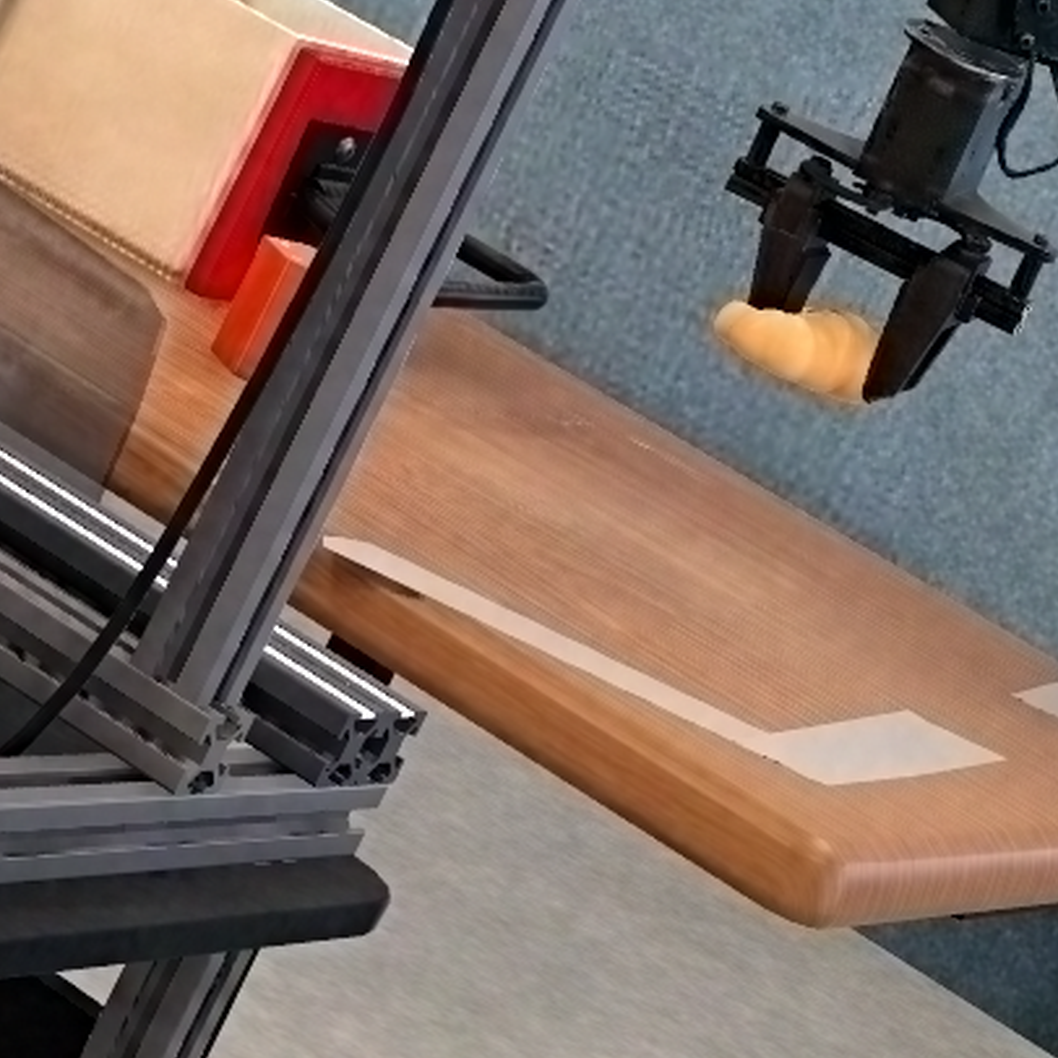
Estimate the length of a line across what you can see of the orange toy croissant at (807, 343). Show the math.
Real size ≈ 4.8 cm
Edges: (719, 311), (869, 365)
Size in the image = √((869 − 719)² + (365 − 311)²) = 159 px
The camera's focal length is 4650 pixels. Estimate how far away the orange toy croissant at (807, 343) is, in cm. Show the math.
Depth = focal length × real size / size in the image = 4650 × 4.8 / 159 = 140.4 cm
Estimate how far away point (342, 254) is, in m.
1.021
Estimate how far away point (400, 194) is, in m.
1.023
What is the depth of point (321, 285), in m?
1.022
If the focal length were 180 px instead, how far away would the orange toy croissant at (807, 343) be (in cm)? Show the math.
Depth = focal length × real size / size in the image = 180 × 4.8 / 159 = 5.4 cm
